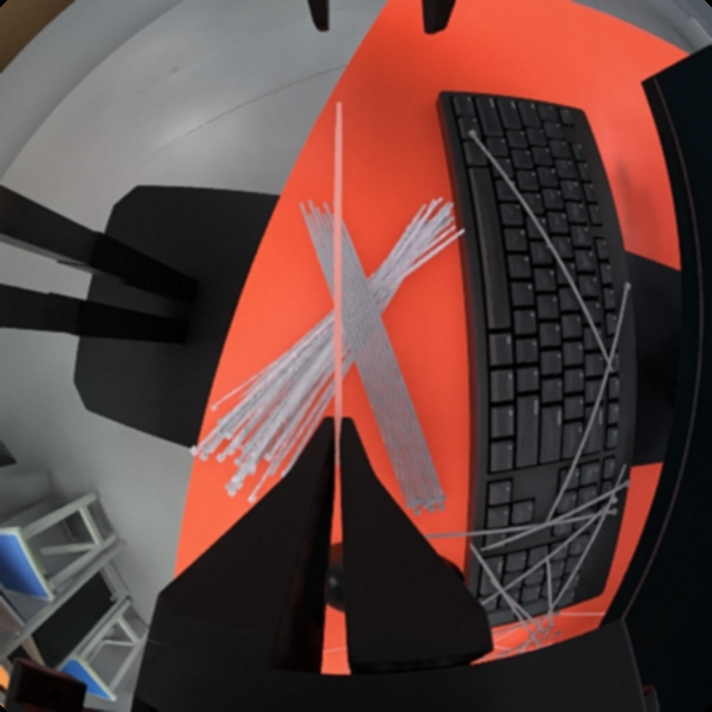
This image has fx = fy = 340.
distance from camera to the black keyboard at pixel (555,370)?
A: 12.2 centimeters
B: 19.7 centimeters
B
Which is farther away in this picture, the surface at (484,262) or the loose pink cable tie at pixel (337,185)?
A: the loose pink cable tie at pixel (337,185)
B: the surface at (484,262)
B
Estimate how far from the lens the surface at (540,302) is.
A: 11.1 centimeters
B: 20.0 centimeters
B
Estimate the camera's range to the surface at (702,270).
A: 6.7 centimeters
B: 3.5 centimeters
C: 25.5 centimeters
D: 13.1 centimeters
D
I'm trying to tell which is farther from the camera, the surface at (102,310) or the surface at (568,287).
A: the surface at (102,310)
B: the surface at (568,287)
A
